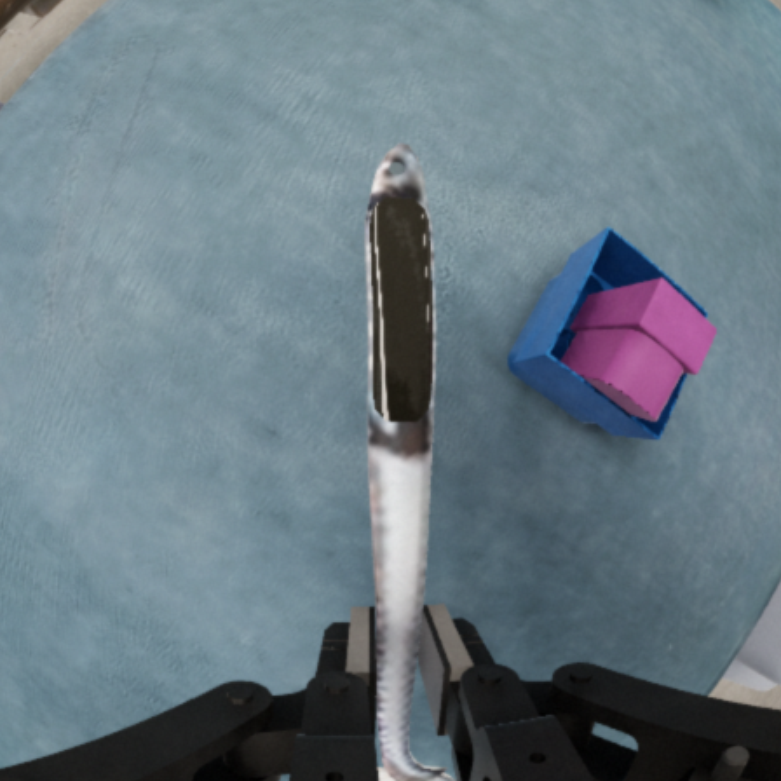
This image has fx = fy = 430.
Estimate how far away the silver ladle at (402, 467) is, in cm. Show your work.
True span ~ 1.6 cm
Endpoints: (368, 469), (430, 466)
Span in the image = sqrt((430 - 368)**2 + (469 - 466)**2) = 62 px
Depth = focal length * true span / span in the image = 430 * 1.6 / 62 = 11.1 cm
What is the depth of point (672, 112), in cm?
22.4
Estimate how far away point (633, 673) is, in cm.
17.3
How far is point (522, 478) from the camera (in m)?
0.192
